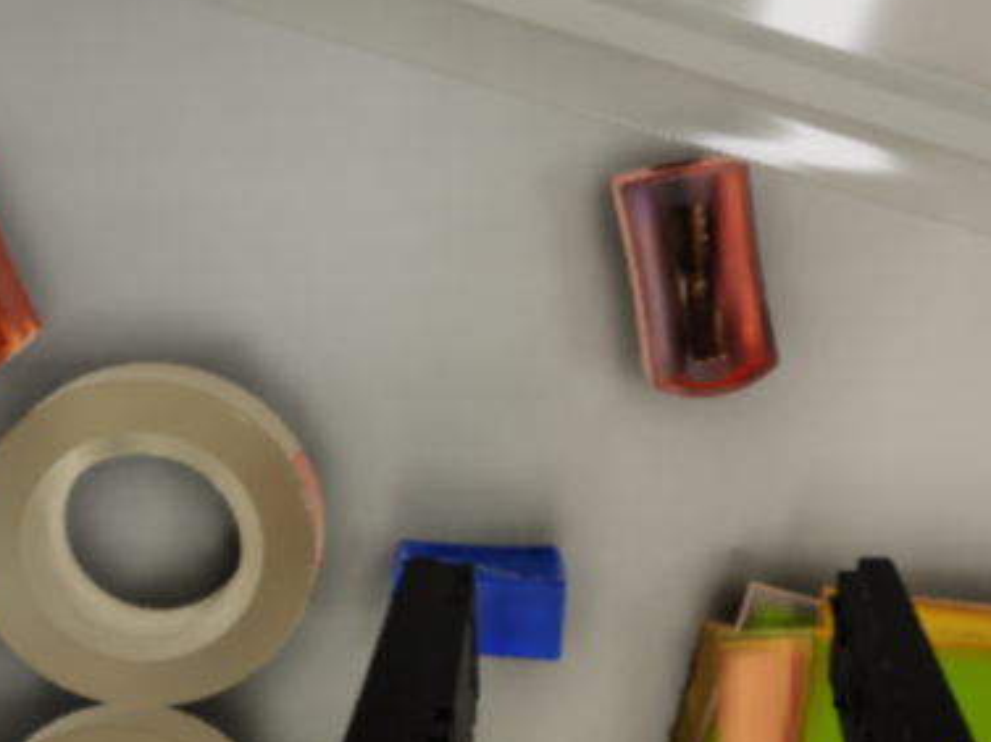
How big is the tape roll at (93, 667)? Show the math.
Actual size: about 5.1 cm
Opposite edges: (23, 660), (273, 410)
Size in pixels = sqrt((273 - 23)^2 + (660 - 410)^2) = 354 px
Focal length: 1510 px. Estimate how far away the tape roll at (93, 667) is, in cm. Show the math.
Distance from the camera = focal length * actual size / size in pixels = 1510 * 5.1 / 354 = 21.8 cm
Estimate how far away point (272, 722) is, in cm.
24.0
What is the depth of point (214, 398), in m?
0.217
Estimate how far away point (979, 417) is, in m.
0.241
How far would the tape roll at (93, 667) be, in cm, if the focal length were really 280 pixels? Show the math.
Distance from the camera = focal length * actual size / size in pixels = 280 * 5.1 / 354 = 4.0 cm
